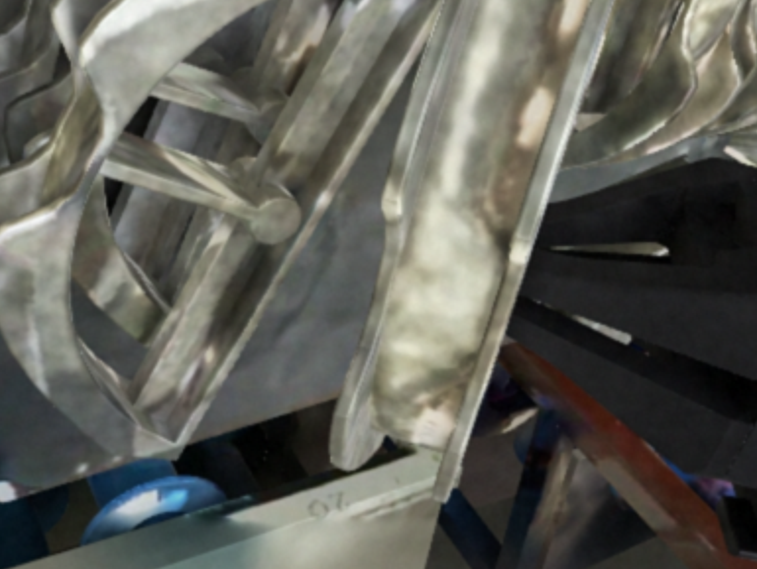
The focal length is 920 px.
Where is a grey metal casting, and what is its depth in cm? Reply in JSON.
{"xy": [478, 97], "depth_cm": 18.6}
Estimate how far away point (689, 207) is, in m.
0.22
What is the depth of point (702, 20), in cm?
34.4
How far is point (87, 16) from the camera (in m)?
0.24
